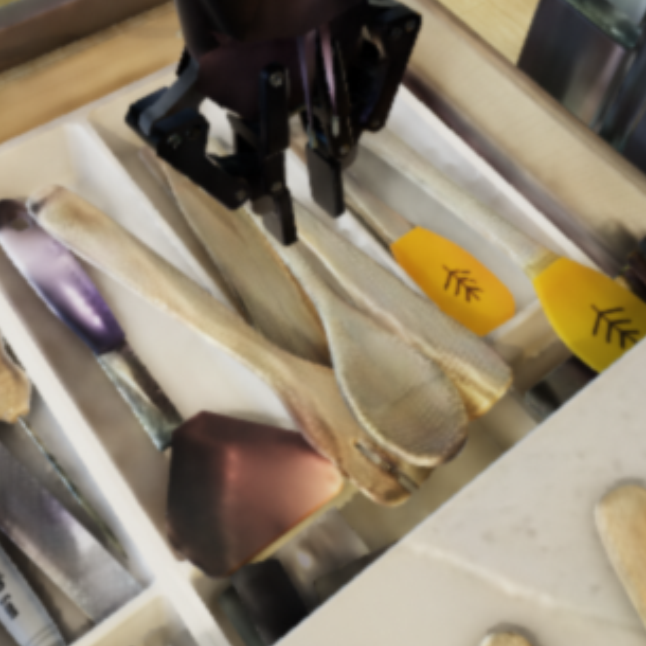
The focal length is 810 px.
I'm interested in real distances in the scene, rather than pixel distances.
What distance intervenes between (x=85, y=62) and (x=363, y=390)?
26.5cm

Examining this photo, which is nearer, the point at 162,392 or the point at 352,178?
the point at 162,392

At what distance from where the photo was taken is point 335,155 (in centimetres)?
36.8

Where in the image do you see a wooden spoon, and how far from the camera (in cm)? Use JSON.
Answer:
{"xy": [420, 414], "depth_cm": 40.5}

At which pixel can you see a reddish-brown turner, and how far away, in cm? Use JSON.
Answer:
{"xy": [223, 496], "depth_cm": 40.5}

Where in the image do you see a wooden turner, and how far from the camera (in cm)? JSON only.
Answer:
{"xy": [464, 354], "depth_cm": 42.5}

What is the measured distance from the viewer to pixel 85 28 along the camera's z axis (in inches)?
18.99

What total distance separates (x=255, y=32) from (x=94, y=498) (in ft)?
0.884

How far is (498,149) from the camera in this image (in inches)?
20.90

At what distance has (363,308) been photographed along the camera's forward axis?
453 millimetres

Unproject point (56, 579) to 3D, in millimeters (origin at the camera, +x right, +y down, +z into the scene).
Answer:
(-127, 121, 411)

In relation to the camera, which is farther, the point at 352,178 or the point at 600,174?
the point at 352,178

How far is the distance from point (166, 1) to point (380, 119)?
0.702ft

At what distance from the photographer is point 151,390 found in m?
0.466

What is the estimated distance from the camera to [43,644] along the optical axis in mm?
397

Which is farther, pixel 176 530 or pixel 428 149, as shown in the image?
pixel 428 149

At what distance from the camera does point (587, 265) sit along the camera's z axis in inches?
18.40

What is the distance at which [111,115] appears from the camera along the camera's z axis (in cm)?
52.1

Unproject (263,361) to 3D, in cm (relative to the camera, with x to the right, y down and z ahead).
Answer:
(-3.0, 1.8, 42.5)

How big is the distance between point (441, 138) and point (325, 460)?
9.17 inches
